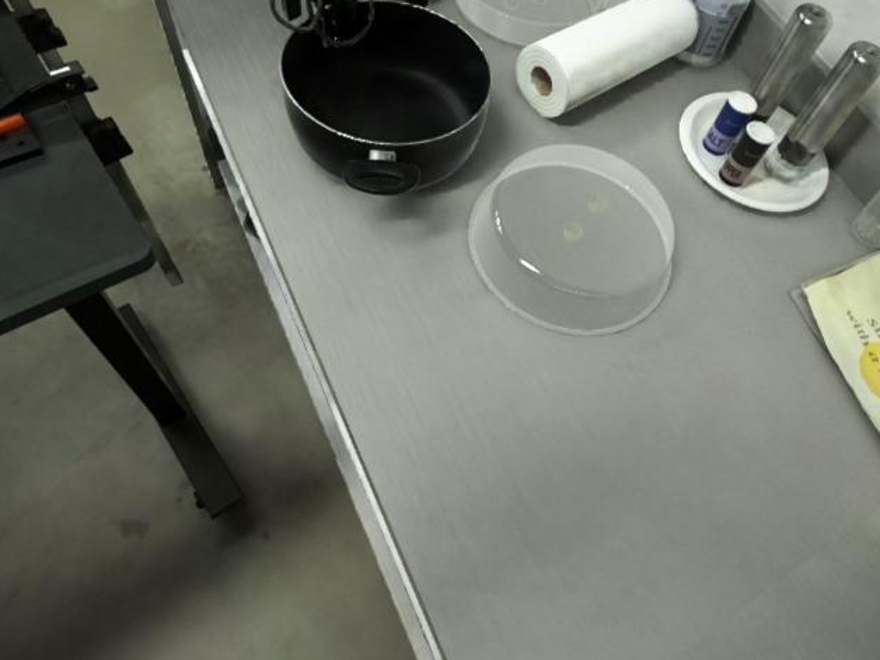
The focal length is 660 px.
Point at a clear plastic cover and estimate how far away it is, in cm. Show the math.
Pixel: (528, 223)
Opposite edges: (468, 239), (674, 239)
Size in pixels = 674 − 468 = 206 px
Actual size ≈ 24.4 cm
Distance = focal length × actual size / size in pixels = 660 × 24.4 / 206 = 78.2 cm
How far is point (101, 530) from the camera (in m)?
1.34
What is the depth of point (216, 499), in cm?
133.6
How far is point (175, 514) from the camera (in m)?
1.38
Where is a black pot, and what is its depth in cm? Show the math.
Pixel: (425, 125)
Opposite edges: (305, 152), (466, 30)
Size in pixels = √((466 − 305)² + (152 − 30)²) = 202 px
Actual size ≈ 25.9 cm
Distance = focal length × actual size / size in pixels = 660 × 25.9 / 202 = 84.6 cm
